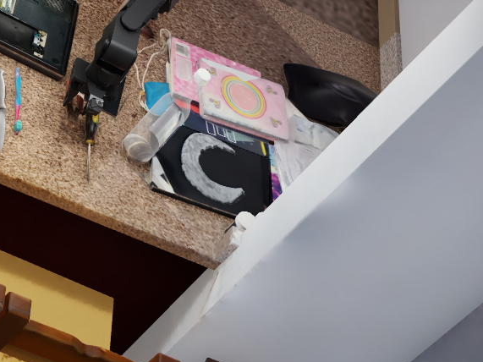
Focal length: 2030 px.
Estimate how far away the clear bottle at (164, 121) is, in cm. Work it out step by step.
Actual size ~ 7.0 cm
Edges: (150, 108), (176, 131)
Size in the image = sqrt((176 - 150)**2 + (131 - 108)**2) = 35 px
Distance = focal length * actual size / size in the image = 2030 * 7.0 / 35 = 406.0 cm
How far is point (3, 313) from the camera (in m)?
3.709
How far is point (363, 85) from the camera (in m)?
4.789
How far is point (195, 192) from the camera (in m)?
4.282
